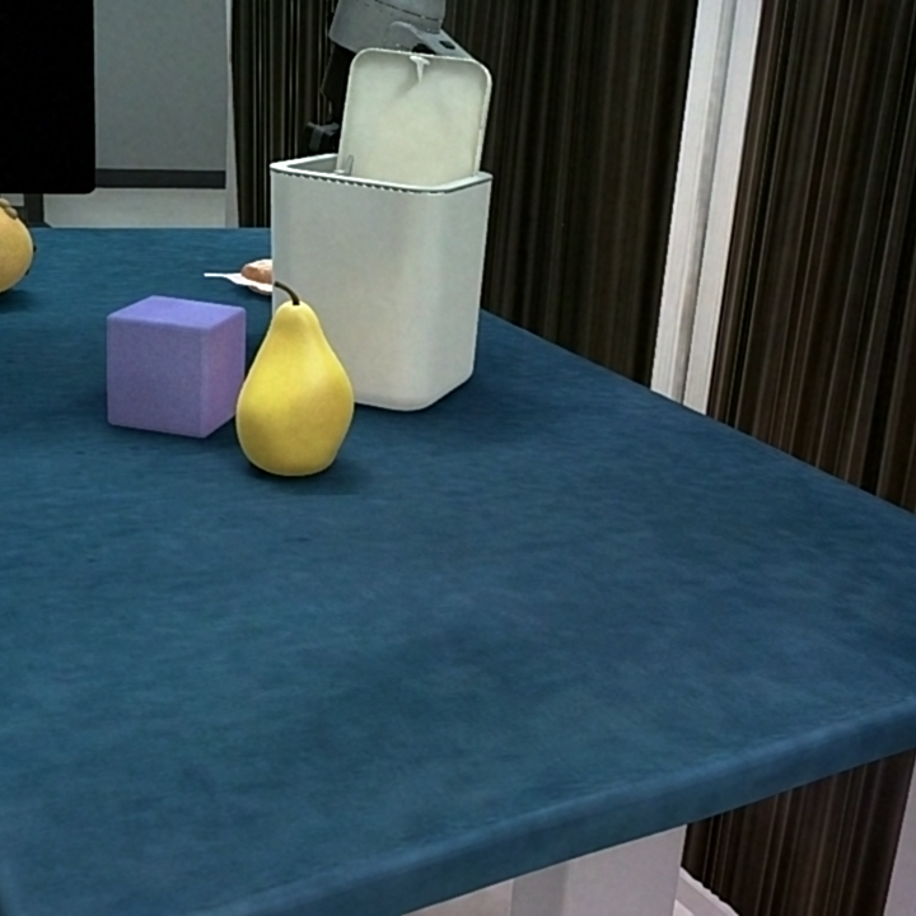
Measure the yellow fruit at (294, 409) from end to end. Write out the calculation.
True span ≈ 9.6 cm
Edges: (275, 473), (320, 326)
Span in the image = sqrt((320 - 275)^2 + (473 - 326)^2) = 154 px
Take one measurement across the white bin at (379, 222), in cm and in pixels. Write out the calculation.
True span ≈ 28.3 cm
Edges: (358, 402), (392, 50)
Span in the image = sqrt((392 - 358)^2 + (402 - 50)^2) = 354 px
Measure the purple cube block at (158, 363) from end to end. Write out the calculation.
True span ≈ 9.5 cm
Edges: (107, 357), (244, 375)
Span in the image = sqrt((244 - 107)^2 + (375 - 357)^2) = 138 px
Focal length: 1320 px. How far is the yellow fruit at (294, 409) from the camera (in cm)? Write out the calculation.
Distance = focal length * true span / span in the image = 1320 * 9.6 / 154 = 82.3 cm
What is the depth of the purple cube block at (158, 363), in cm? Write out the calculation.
Distance = focal length * true span / span in the image = 1320 * 9.5 / 138 = 90.9 cm
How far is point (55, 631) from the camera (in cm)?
61.3
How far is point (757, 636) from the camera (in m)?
0.68
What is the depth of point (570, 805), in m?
0.52
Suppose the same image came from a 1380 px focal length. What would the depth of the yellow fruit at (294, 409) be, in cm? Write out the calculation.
Distance = focal length * true span / span in the image = 1380 * 9.6 / 154 = 86.0 cm
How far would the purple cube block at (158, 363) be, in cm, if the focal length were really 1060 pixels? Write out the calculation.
Distance = focal length * true span / span in the image = 1060 * 9.5 / 138 = 73.0 cm
